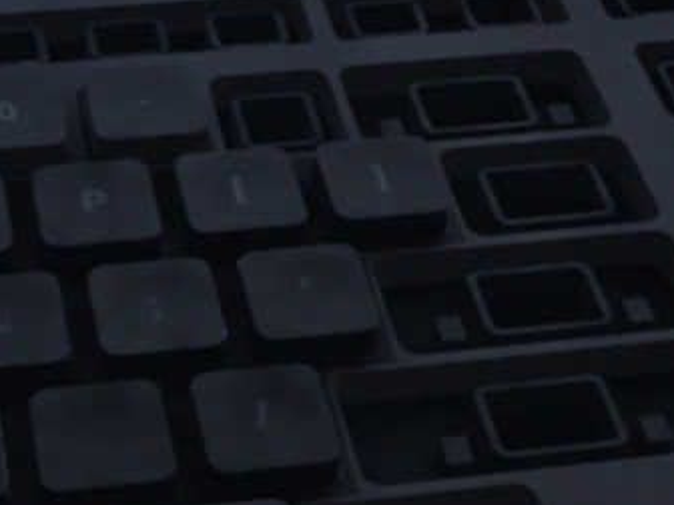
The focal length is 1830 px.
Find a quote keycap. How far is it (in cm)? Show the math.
Position in the image: (307, 325)
Opposite edges: (238, 310), (372, 296)
Span in pixels = √((372 - 238)² + (310 - 296)²) = 135 px
Physical span ≈ 1.7 cm
Depth = focal length · physical span / span in pixels = 1830 · 1.7 / 135 = 23.0 cm
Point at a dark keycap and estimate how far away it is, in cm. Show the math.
Position in the image: (137, 99)
Opposite edges: (84, 118), (202, 108)
Span in pixels = √((202 - 84)² + (118 - 108)²) = 118 px
Physical span ≈ 1.6 cm
Depth = focal length · physical span / span in pixels = 1830 · 1.6 / 118 = 24.8 cm
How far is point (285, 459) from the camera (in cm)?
20.9
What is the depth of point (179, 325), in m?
0.224
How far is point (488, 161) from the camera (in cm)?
25.7
